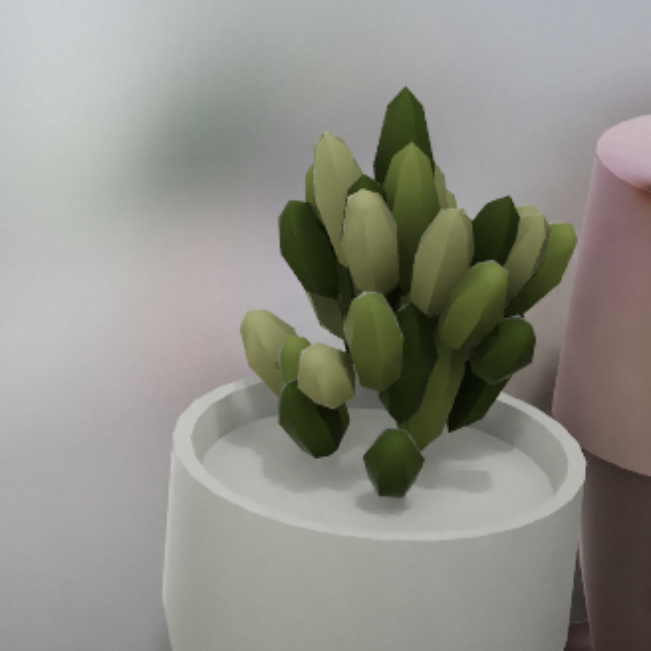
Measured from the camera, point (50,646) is 75 cm away.
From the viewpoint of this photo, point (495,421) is 71 cm away.
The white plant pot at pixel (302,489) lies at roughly 69 cm from the camera.
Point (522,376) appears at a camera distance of 77 cm.
